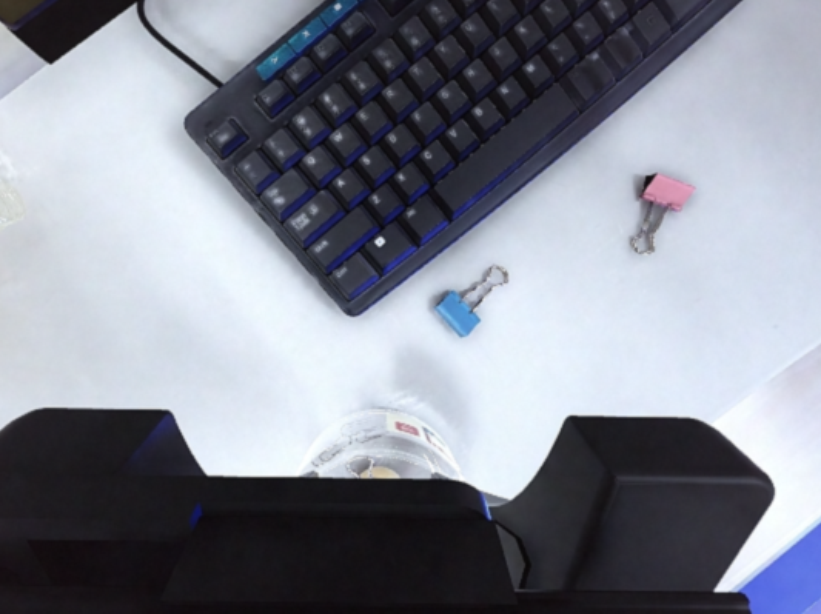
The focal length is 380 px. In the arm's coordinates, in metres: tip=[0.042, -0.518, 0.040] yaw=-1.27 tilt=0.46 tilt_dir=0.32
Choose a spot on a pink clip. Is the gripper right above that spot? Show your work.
Pink clip: pixel (669, 194)
Spot straight below the gripper: (377, 421)
Error right in the picture ≈ 0.177 m
Error up in the picture ≈ 0.145 m
Picture right, in the arm's axes = (cos(yaw), sin(yaw)) = (cos(-1.27), sin(-1.27)) = (0.296, -0.955)
Picture up, in the arm's axes = (-sin(yaw), cos(yaw)) = (0.955, 0.296)
Move = error right × picture right + error up × picture up = 0.177 × (0.296, -0.955) + 0.145 × (0.955, 0.296) = (0.191, -0.126) m
New position = tip + move = (0.042, -0.518) + (0.191, -0.126) = (0.233, -0.644) m
Length of the move = √(0.191² + (-0.126)²) = 0.229 m
Lined up (within 0.02 m)? 0.229 ≥ 0.02, so no
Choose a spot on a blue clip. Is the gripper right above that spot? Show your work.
Blue clip: pixel (453, 313)
Spot straight below the gripper: (377, 421)
Error right in the picture ≈ 0.044 m
Error up in the picture ≈ 0.069 m
Picture right, in the arm's axes = (cos(yaw), sin(yaw)) = (cos(-1.27), sin(-1.27)) = (0.296, -0.955)
Picture up, in the arm's axes = (-sin(yaw), cos(yaw)) = (0.955, 0.296)
Move = error right × picture right + error up × picture up = 0.044 × (0.296, -0.955) + 0.069 × (0.955, 0.296) = (0.079, -0.022) m
New position = tip + move = (0.042, -0.518) + (0.079, -0.022) = (0.121, -0.540) m
Length of the move = √(0.079² + (-0.022)²) = 0.082 m
Lined up (within 0.02 m)? 0.082 ≥ 0.02, so no
